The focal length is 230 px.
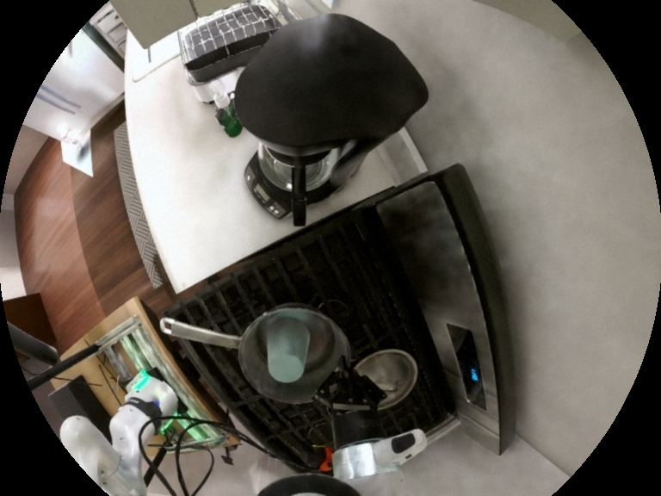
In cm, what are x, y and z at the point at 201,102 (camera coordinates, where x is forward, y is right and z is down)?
(46.2, -34.7, -39.1)

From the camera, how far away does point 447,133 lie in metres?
0.329

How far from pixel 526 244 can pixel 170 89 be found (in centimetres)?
92.3

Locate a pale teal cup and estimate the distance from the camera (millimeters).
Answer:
[288,348], 331 millimeters

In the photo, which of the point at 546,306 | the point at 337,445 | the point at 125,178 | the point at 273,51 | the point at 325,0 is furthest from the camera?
the point at 125,178

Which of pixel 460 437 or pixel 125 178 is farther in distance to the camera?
pixel 125 178

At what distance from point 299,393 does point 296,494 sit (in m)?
0.298

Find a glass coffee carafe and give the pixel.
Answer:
(279, 178)

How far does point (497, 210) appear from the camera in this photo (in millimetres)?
304

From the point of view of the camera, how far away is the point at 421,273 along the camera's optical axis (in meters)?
0.374

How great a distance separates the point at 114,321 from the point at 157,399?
302 mm

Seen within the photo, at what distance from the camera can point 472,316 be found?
11.43 inches

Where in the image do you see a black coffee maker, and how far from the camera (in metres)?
[359, 98], 0.202 metres

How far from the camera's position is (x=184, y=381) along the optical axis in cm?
52.9

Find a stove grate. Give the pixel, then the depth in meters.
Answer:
(265, 263), 0.471 meters

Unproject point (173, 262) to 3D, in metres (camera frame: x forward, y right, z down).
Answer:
(0.468, -0.384, 0.035)

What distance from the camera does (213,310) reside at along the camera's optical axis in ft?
1.591

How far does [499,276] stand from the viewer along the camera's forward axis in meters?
0.273

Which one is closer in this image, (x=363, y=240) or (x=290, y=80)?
(x=290, y=80)

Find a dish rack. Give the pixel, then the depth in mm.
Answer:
(200, 89), 368 mm

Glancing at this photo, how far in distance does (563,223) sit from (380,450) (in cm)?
37.0

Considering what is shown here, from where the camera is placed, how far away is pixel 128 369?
1.590 feet
